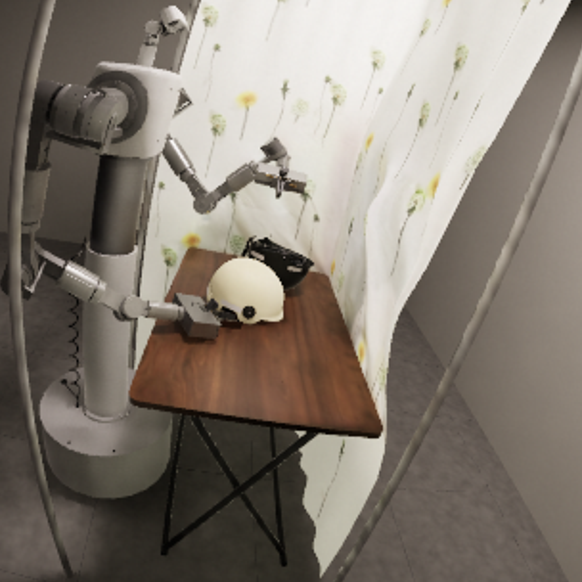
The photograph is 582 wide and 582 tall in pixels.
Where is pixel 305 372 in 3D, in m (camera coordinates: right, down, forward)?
(0.037, 0.215, 1.155)

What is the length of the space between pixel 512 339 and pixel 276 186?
5.659 ft

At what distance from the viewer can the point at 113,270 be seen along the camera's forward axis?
3.989ft

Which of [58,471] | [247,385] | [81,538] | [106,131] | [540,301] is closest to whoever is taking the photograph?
[106,131]

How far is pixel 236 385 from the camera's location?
3.381ft

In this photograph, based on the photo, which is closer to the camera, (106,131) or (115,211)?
(106,131)

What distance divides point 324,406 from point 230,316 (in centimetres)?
42.5

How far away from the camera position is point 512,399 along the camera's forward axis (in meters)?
2.186

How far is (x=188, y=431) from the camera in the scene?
6.091 ft

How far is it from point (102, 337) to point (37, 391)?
862 mm

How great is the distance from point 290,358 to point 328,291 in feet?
1.864

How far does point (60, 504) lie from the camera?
4.351 feet

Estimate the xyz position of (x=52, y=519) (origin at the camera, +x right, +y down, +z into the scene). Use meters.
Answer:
(-0.662, 0.571, 0.955)

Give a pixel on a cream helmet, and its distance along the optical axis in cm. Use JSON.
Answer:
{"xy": [251, 282], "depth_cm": 130.0}

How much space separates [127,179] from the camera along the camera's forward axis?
1.127 m

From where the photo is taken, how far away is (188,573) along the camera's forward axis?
4.008 feet

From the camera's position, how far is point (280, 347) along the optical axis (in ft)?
4.078

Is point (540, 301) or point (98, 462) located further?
point (540, 301)
